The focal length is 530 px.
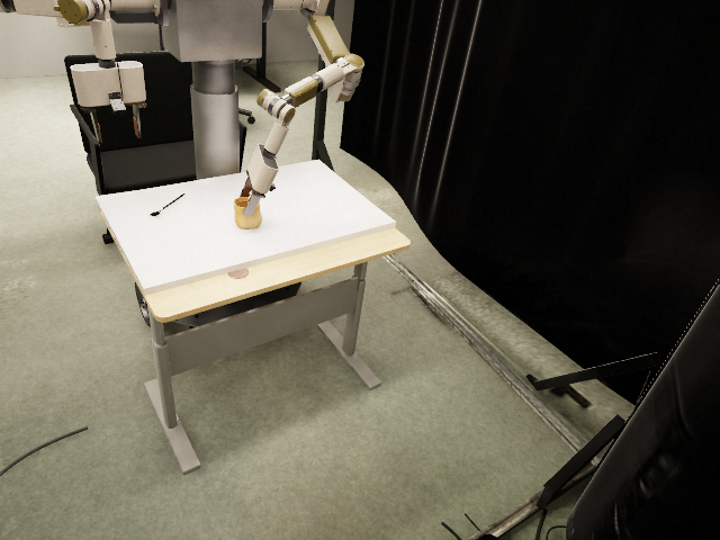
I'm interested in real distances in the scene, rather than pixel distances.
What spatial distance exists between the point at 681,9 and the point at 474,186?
41.69 inches

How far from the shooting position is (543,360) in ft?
7.52

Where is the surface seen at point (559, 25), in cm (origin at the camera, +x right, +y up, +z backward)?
(73.7, 90.3, -195.6)

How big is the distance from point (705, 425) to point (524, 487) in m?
0.79

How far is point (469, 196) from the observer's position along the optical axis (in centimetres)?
254.1

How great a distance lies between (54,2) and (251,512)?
4.645ft

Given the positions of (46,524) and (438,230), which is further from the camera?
(438,230)

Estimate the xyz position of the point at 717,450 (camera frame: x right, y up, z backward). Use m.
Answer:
(0.756, -0.382, -1.121)

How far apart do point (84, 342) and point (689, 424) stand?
2010 mm

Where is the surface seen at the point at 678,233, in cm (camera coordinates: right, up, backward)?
(107.8, 12.4, -179.0)

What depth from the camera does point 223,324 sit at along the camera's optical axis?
1658 millimetres

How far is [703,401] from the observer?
112.2 centimetres

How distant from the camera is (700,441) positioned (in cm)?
114.2

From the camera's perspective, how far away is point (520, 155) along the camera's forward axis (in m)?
2.26

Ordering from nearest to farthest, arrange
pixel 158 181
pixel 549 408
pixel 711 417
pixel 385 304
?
pixel 711 417 < pixel 549 408 < pixel 158 181 < pixel 385 304

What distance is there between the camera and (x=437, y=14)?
272.2 cm

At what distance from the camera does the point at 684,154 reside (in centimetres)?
173.2

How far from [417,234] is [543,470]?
1501 millimetres

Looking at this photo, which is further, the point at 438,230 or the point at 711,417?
the point at 438,230

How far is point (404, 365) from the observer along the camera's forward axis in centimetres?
217.2

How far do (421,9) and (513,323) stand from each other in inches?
67.53

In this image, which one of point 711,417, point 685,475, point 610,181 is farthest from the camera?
point 610,181

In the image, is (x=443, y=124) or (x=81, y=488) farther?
(x=443, y=124)
